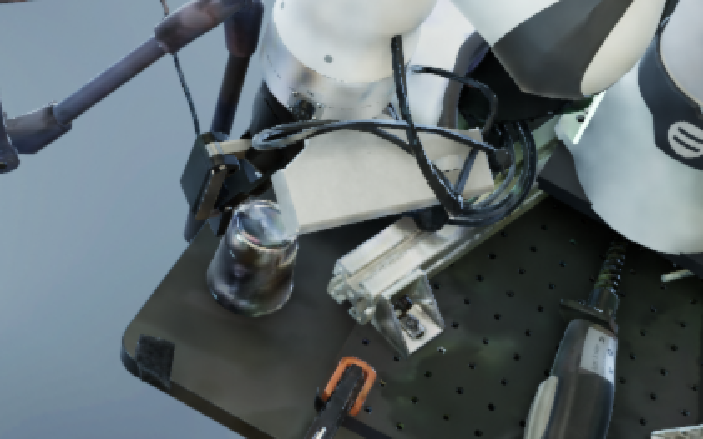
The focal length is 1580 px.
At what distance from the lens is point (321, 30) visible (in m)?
0.889

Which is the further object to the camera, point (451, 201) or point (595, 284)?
point (595, 284)

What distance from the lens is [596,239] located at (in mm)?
1259

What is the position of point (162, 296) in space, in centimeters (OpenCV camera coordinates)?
(-13.8, 5.6, 115.6)

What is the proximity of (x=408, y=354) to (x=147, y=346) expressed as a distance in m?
0.187

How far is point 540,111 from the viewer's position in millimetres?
1241

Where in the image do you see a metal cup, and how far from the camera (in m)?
(256, 286), 1.137 m

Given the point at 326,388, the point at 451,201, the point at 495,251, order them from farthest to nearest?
the point at 495,251 > the point at 326,388 > the point at 451,201

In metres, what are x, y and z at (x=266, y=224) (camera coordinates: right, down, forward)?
(-0.061, 0.004, 1.128)

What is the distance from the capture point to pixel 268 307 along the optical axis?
1160mm

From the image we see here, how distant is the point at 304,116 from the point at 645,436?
1.287 feet

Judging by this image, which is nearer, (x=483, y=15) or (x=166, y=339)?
(x=483, y=15)

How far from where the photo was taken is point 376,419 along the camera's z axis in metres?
1.116

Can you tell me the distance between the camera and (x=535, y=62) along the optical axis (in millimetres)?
880

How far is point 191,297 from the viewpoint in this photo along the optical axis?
1160mm

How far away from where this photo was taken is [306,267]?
47.20 inches

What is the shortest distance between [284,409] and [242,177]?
0.180 m

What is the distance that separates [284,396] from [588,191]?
0.287 m
